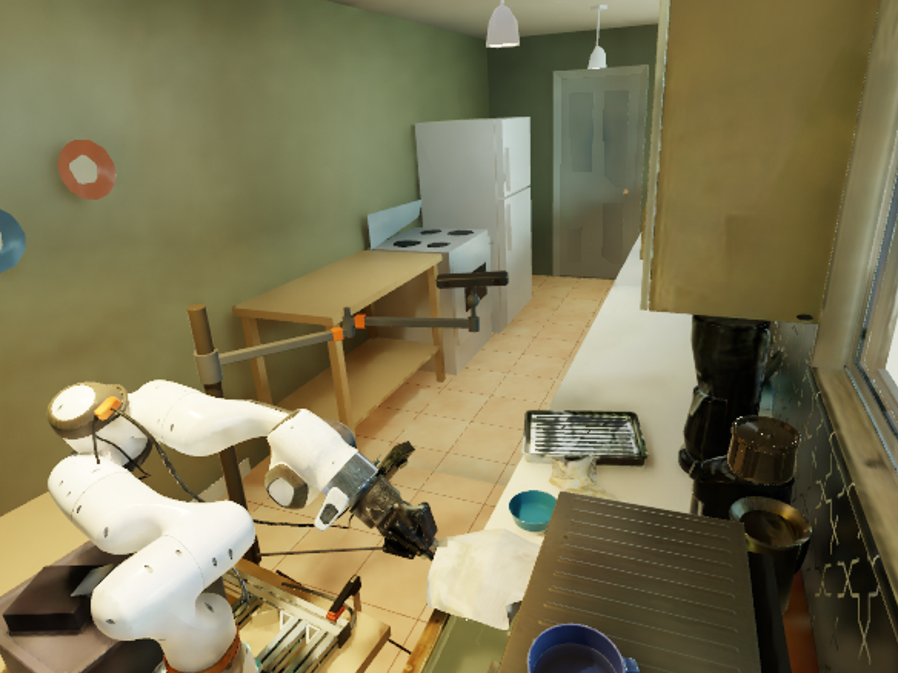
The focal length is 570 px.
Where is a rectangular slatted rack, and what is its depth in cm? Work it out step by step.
Location: (621, 434)
Opposite edges: (530, 434), (634, 437)
Size in the image = sqrt((634 - 530)**2 + (437 - 434)**2) = 104 px
Real size ~ 28.6 cm
Distance = focal length * real size / size in the image = 570 * 28.6 / 104 = 156.8 cm
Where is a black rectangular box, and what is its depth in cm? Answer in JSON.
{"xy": [51, 604], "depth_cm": 101.0}
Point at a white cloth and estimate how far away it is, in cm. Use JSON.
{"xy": [497, 558], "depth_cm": 89.8}
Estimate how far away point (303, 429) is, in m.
0.92
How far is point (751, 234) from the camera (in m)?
1.18
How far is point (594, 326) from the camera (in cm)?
241.5
